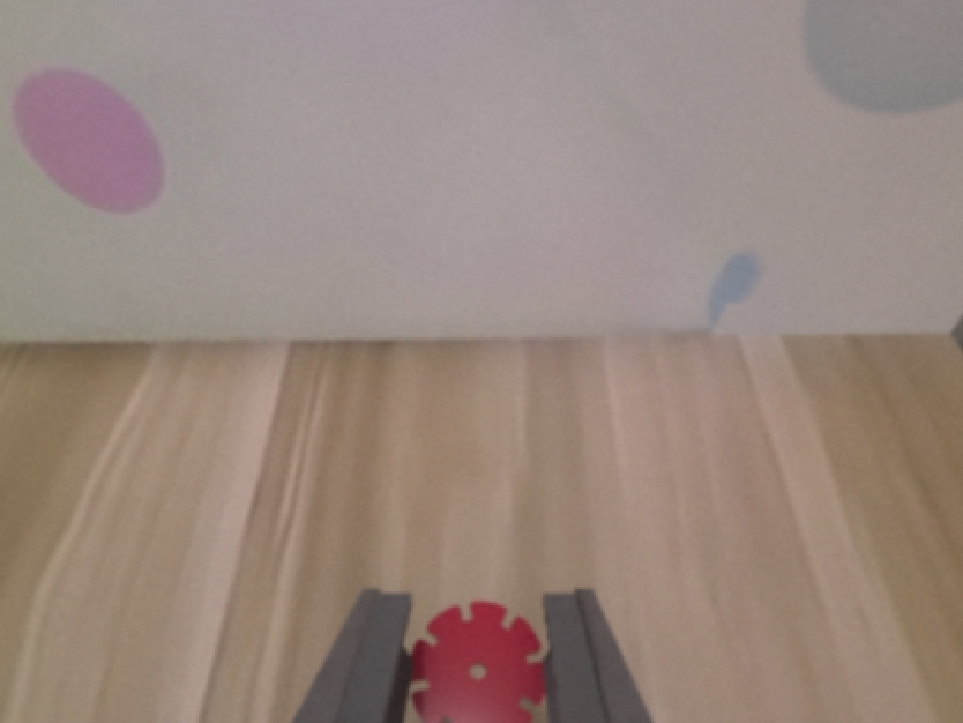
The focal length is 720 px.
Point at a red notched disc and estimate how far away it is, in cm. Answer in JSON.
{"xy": [486, 710], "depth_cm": 16.2}
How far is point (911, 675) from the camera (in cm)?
22.9
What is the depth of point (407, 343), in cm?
32.4
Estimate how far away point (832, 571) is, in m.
0.252
